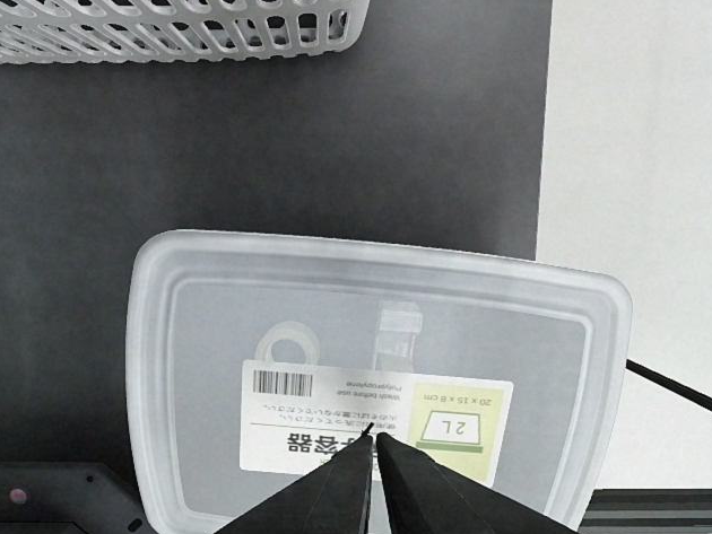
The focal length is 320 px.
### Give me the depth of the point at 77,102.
roughly 20.8 cm

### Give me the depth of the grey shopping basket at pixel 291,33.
roughly 16.1 cm

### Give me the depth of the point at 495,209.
roughly 21.5 cm

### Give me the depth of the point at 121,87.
roughly 20.7 cm

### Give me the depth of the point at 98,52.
roughly 17.9 cm

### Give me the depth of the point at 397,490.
roughly 8.9 cm

